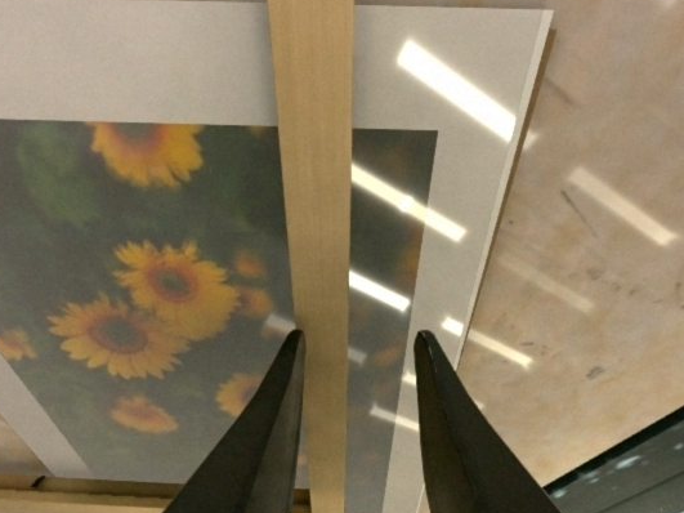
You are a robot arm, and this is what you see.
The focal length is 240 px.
Pixel (657, 447) — depth, in mm? Return JSON.
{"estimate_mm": 172}
What's the depth of pixel (533, 177) in this frame, in mm? Return JSON.
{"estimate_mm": 100}
Distance from camera to pixel (524, 388): does it exceed 80 mm? Return JSON.
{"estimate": true}
is the camera less than 300 mm away from pixel (468, 322)
Return JSON.
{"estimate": true}
